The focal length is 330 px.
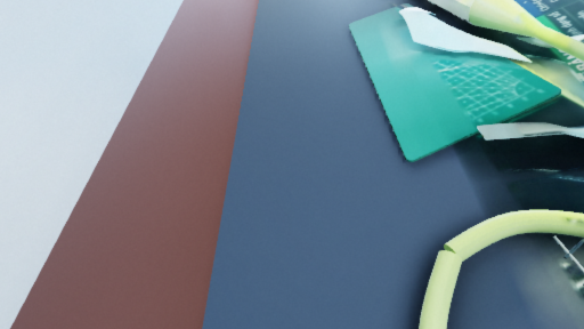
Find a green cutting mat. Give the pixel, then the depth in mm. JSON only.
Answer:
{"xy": [439, 89], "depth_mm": 240}

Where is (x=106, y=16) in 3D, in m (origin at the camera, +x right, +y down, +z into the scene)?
(-0.503, -0.399, 0.917)

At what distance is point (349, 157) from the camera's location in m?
0.229

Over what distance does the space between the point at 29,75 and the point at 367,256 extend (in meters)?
0.766

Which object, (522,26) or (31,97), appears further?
(31,97)

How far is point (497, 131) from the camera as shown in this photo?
0.181 meters

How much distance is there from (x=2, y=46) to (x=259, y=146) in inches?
25.58

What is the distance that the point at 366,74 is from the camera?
28.5 cm

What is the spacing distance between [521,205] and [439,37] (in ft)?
0.523

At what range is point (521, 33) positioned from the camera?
0.237 m

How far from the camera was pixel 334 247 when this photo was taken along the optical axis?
18.6 centimetres

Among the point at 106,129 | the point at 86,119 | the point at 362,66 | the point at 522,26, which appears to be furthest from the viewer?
the point at 106,129

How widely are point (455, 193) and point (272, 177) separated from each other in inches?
4.71

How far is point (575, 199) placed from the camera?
0.536 ft

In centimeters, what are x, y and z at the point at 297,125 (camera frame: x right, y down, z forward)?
(0.4, -3.1, 26.9)

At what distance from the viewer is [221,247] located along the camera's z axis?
0.690 ft

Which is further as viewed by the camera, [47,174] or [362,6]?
[47,174]

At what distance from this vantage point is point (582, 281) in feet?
0.457
